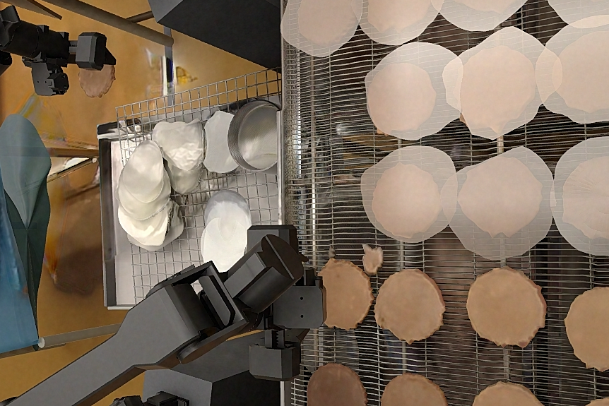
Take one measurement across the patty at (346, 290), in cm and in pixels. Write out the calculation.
Physical size ≈ 9.3 cm
Edges: (342, 260), (352, 328)
Size in pixels = √((352 - 342)² + (328 - 260)²) = 69 px
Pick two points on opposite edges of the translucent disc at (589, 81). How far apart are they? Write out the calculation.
Physical size ≈ 12.2 cm
Edges: (586, 123), (595, 15)
Size in pixels = √((595 - 586)² + (123 - 15)²) = 108 px
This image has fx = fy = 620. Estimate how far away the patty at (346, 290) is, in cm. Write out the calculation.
Depth = focal length · physical size / size in pixels = 620 · 9.3 / 69 = 83.6 cm
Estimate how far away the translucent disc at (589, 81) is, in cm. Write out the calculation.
Depth = focal length · physical size / size in pixels = 620 · 12.2 / 108 = 70.0 cm
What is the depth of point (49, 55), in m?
1.045
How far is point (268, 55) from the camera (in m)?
1.284
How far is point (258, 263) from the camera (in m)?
0.597
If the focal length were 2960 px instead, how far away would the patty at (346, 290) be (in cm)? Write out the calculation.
Depth = focal length · physical size / size in pixels = 2960 · 9.3 / 69 = 399.0 cm
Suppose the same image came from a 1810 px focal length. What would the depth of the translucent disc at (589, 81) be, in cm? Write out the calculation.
Depth = focal length · physical size / size in pixels = 1810 · 12.2 / 108 = 204.5 cm
